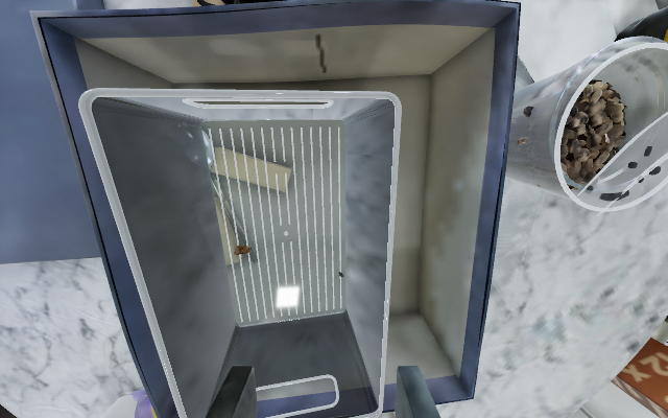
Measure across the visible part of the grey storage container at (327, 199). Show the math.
Actual span: about 15.4 cm
Edge pixels: (125, 252), (392, 255)
Apparent span = sqrt((392 - 125)^2 + (255 - 252)^2) = 267 px
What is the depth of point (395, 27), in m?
0.15
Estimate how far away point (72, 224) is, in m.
0.22
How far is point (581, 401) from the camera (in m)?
0.40
